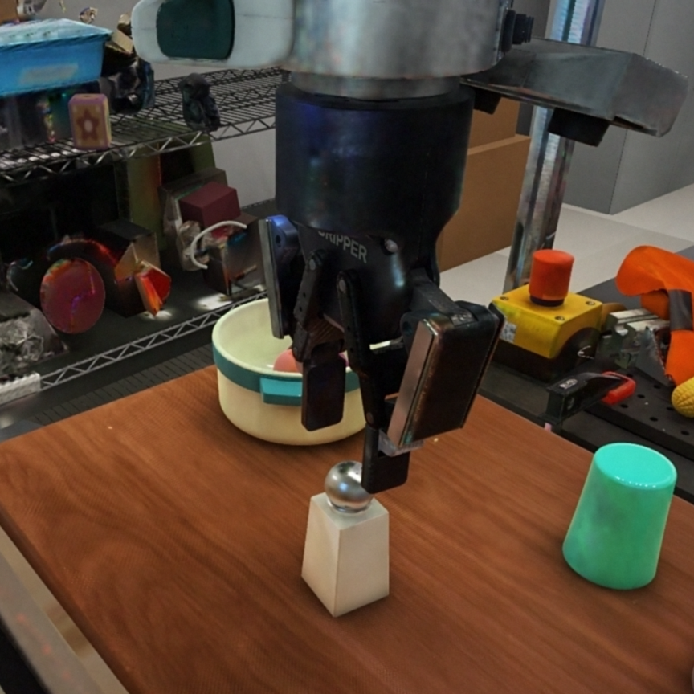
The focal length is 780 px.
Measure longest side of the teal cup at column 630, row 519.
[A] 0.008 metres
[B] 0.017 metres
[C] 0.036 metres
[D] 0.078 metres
[D] 0.078 metres

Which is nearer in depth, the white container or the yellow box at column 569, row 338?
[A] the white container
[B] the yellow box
[A] the white container

